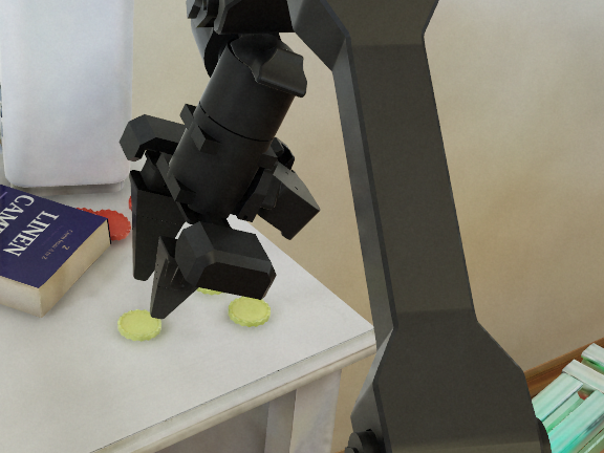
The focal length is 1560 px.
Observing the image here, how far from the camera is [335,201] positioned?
1.682 metres

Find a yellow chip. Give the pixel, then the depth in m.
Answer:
[149,326], 1.143 m

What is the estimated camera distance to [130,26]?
3.957ft

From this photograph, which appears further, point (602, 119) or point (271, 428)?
point (602, 119)

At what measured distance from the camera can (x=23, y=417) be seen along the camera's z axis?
105.9 centimetres

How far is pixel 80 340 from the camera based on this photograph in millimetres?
1131

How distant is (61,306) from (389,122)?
0.503 meters

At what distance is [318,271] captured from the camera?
1726 millimetres

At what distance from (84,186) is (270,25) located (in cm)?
32.5

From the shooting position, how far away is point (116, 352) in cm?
112.3

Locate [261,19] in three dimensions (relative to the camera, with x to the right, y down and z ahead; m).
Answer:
(-0.026, -0.133, 1.002)

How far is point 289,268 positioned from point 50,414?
247 millimetres

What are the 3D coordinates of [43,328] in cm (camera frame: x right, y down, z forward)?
(-18.8, 7.4, 113.8)

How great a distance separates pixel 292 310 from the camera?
3.875 ft

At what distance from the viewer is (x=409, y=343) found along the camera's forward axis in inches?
26.62

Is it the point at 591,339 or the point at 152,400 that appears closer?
the point at 152,400

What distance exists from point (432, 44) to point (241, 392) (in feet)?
2.117

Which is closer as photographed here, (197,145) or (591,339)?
(197,145)
